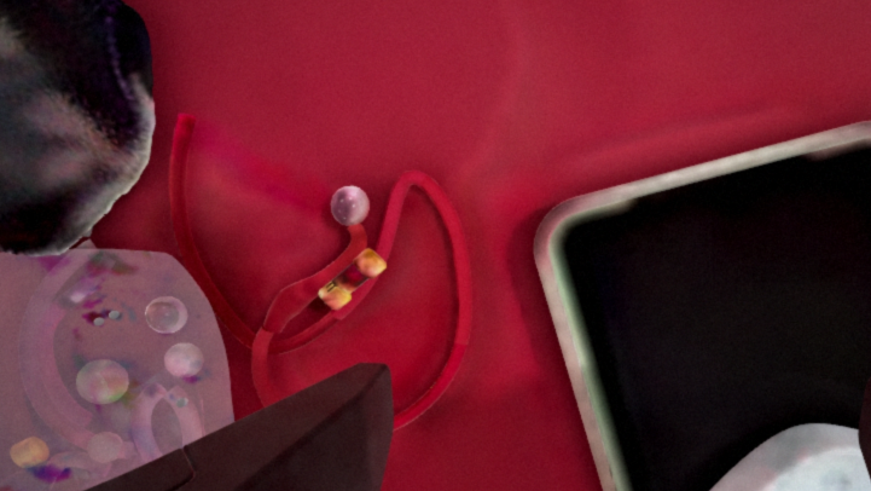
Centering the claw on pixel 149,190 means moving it 99 millimeters left and 12 millimeters up.
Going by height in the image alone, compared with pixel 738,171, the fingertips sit lower.
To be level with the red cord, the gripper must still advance 56 millimeters.
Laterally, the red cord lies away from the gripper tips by 53 millimeters left.
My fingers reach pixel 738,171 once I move 25 millimeters right, 20 millimeters up and 59 millimeters forward.
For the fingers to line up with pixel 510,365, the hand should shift 21 millimeters left.
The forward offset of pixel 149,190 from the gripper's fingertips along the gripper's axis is 72 millimeters.
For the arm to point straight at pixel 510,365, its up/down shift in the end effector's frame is 27 millimeters down.
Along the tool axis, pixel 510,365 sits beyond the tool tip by 68 millimeters.
